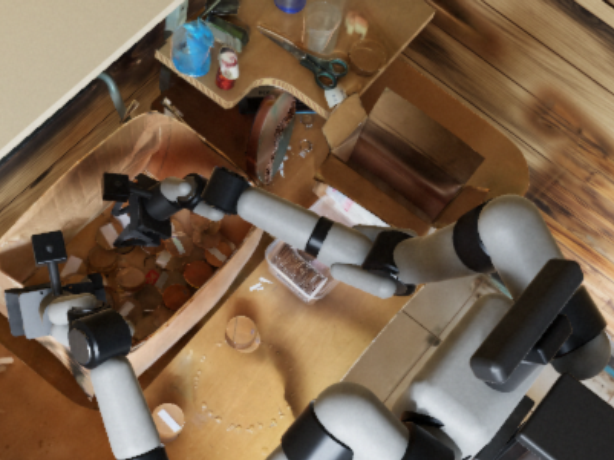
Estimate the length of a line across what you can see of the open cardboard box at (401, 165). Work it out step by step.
Actual size ≈ 19.8 cm
Endpoints: (366, 219), (433, 118)
Apparent size = √((433 - 366)² + (219 - 118)²) = 121 px
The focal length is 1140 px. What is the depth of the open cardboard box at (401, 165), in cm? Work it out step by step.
Distance = focal length × actual size / apparent size = 1140 × 19.8 / 121 = 186.5 cm
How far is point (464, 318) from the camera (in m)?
1.400
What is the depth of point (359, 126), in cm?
190.6
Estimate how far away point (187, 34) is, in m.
1.871
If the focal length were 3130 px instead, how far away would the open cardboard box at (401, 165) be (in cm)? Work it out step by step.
Distance = focal length × actual size / apparent size = 3130 × 19.8 / 121 = 512.2 cm
